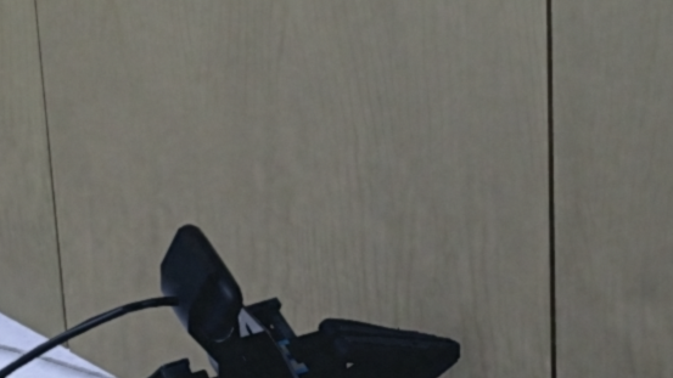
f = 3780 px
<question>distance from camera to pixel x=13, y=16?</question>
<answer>It's about 2.49 m away.</answer>
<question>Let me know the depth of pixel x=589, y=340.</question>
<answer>Approximately 2.20 m.</answer>
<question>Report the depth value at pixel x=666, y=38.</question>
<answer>The camera is 2.05 m from pixel x=666, y=38.</answer>
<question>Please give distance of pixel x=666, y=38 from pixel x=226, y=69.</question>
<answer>Around 0.39 m.</answer>
